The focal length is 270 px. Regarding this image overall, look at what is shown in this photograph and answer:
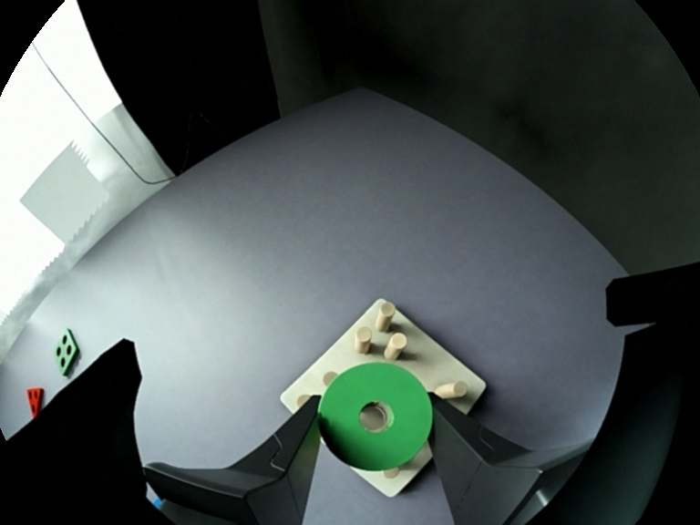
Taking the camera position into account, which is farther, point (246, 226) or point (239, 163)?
point (239, 163)

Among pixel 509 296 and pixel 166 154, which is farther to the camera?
pixel 166 154

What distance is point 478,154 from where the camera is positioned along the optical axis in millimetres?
315

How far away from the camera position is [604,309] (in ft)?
0.652

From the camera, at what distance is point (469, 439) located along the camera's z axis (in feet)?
0.213

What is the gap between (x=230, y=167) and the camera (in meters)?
0.307

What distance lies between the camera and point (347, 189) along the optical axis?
0.279m

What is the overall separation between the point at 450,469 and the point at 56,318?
1.486 feet

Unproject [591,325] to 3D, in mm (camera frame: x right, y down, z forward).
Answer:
(252, 66, 192)

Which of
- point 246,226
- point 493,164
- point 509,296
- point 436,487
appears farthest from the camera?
point 493,164

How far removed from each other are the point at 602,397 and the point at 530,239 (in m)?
0.190

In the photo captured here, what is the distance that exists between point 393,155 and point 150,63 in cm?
118.6

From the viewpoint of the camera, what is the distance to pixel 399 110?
370 mm

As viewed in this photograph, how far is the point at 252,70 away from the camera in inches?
41.09

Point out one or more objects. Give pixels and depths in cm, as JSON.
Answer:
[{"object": "green ring", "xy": [358, 450], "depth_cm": 8.2}, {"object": "green square", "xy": [67, 347], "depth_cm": 17.3}]

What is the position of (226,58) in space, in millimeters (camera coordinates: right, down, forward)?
(-575, -948, 894)

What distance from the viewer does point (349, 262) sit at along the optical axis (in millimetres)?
233

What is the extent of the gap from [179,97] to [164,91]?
7.9 centimetres
